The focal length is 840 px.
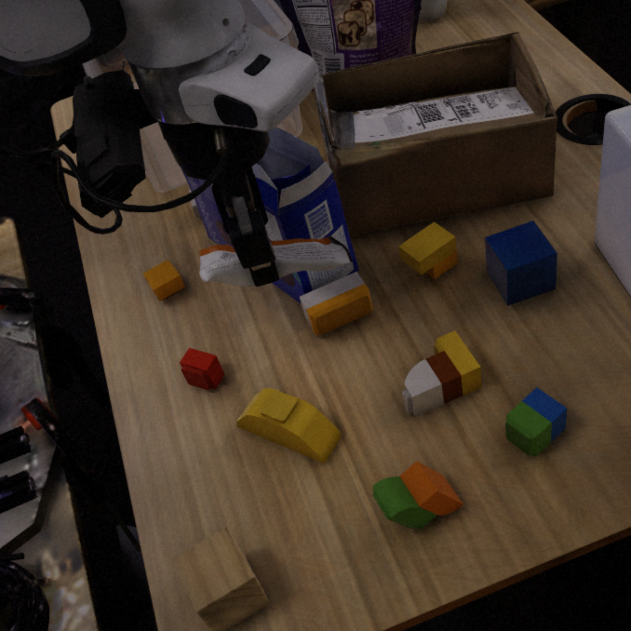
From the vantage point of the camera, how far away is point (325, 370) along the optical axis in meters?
0.819

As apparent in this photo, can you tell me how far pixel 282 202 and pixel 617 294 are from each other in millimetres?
334

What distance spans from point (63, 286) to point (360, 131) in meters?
1.529

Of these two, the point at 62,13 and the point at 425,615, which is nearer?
the point at 62,13

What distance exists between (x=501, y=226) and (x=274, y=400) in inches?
12.83

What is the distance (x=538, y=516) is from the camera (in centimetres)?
68.4

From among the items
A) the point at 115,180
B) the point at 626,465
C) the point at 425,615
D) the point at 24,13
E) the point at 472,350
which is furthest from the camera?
the point at 472,350

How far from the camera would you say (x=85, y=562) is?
0.807 meters

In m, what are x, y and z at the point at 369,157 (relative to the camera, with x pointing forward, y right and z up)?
(0.858, 0.055, 0.161)

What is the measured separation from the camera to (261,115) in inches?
21.27

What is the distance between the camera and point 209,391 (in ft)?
2.718

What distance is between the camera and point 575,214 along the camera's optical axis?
891mm

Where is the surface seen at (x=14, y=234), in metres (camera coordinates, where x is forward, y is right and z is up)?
(1.165, -0.419, 0.113)

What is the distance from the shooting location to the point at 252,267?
0.689 m

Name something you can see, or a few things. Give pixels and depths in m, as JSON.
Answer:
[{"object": "plain wooden cube", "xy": [231, 600], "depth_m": 0.643}, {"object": "snack bar", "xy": [320, 250], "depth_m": 0.733}, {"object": "yellow toy car", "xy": [269, 416], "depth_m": 0.743}, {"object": "blue cube", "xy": [521, 266], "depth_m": 0.792}, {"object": "cardboard box", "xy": [503, 117], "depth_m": 0.863}]

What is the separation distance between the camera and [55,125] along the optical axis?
1191 mm

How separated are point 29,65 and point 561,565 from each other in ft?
4.350

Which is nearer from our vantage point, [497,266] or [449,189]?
[497,266]
